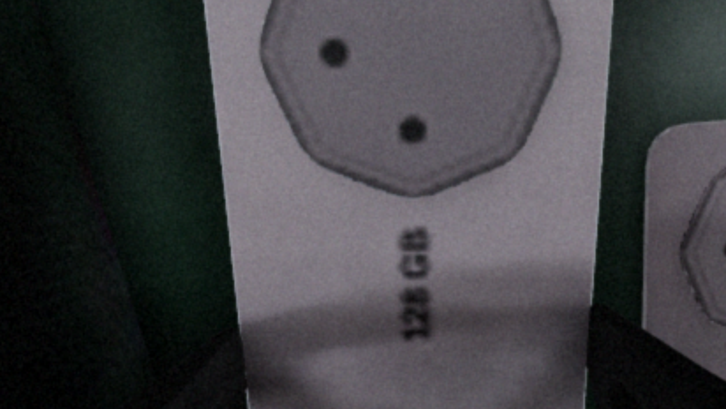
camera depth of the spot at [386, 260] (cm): 10.9
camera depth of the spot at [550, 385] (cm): 11.3
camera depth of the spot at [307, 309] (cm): 11.4
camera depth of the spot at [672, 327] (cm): 13.7
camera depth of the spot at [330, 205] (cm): 10.7
